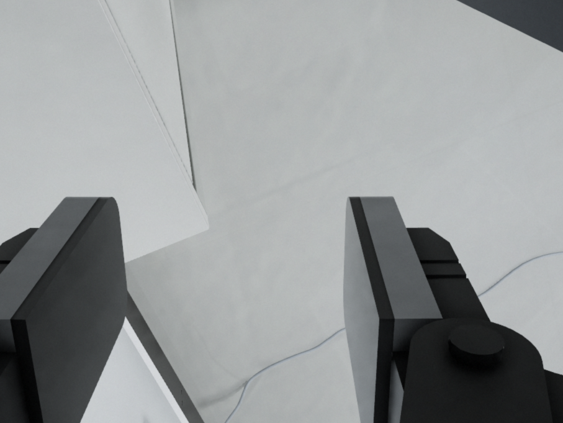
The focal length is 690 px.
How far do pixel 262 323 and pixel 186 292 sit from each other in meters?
0.17

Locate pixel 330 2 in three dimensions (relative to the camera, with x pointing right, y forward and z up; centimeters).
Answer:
(8.0, 112.3, 34.2)

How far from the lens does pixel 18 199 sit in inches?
10.00

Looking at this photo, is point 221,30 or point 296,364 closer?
point 221,30

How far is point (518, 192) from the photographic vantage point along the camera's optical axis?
135.8 centimetres

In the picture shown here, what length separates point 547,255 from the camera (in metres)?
1.44

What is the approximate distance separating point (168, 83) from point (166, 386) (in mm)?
1070

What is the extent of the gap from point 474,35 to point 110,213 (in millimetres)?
1186

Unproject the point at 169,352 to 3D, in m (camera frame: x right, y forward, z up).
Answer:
(-0.224, 1.393, -0.283)

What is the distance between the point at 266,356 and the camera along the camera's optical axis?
56.68 inches

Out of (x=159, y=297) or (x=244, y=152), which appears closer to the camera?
(x=244, y=152)

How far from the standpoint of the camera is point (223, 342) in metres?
1.40

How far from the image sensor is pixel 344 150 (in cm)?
125.1

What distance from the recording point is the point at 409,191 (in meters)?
1.31

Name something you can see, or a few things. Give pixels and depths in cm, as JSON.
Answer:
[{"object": "power cord", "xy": [227, 420], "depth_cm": 138.5}]

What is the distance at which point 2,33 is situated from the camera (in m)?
0.23

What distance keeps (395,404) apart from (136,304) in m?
1.30

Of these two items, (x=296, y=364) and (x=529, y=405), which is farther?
(x=296, y=364)
